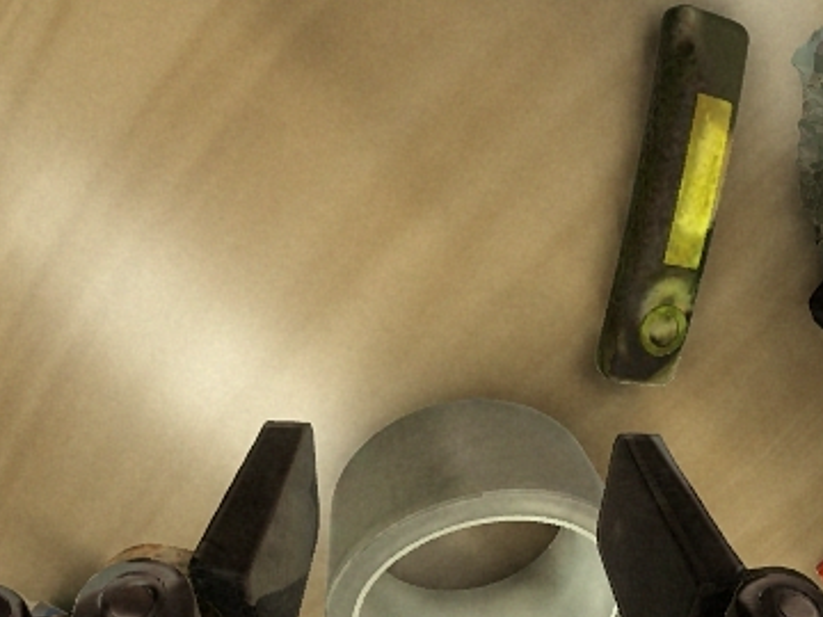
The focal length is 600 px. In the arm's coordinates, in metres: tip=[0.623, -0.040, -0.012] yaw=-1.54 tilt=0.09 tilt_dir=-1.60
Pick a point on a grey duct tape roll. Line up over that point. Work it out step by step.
Grey duct tape roll: at (389, 501)
Spot straight below the gripper: (422, 313)
Gap right in the picture ≈ -0.011 m
Gap up in the picture ≈ -0.036 m
Picture right, in the arm's axes = (cos(yaw), sin(yaw)) = (cos(-1.54), sin(-1.54)) = (0.031, -1.000)
Picture up, in the arm's axes = (-sin(yaw), cos(yaw)) = (1.000, 0.031)
Move = gap right × picture right + gap up × picture up = -0.011 × (0.031, -1.000) + (-0.036) × (1.000, 0.031) = (-0.036, 0.010) m
Target = tip + move = (0.623, -0.040) + (-0.036, 0.010) = (0.587, -0.030) m
Length of the move = √((-0.036)² + 0.010²) = 0.037 m
Lined up before the move (within 0.02 m)? 0.037 ≥ 0.02, so no
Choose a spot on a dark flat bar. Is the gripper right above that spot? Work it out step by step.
Dark flat bar: at (661, 215)
Spot straight below the gripper: (422, 313)
Gap right in the picture ≈ 0.064 m
Gap up in the picture ≈ 0.030 m
Picture right, in the arm's axes = (cos(yaw), sin(yaw)) = (cos(-1.54), sin(-1.54)) = (0.031, -1.000)
Picture up, in the arm's axes = (-sin(yaw), cos(yaw)) = (1.000, 0.031)
Move = gap right × picture right + gap up × picture up = 0.064 × (0.031, -1.000) + 0.030 × (1.000, 0.031) = (0.032, -0.063) m
Target = tip + move = (0.623, -0.040) + (0.032, -0.063) = (0.655, -0.103) m
Length of the move = √(0.032² + (-0.063)²) = 0.071 m
Lined up (within 0.02 m)? 0.071 ≥ 0.02, so no
